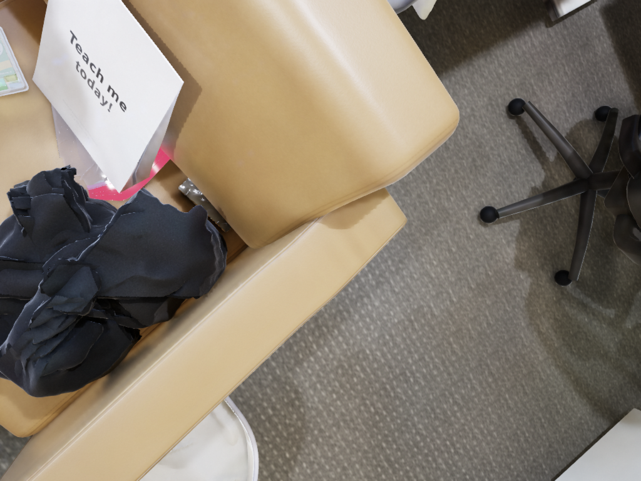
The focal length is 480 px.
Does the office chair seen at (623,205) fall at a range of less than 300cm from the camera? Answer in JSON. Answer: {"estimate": true}
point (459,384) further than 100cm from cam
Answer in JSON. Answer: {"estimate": true}
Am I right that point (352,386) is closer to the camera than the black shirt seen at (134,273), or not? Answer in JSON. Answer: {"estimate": false}
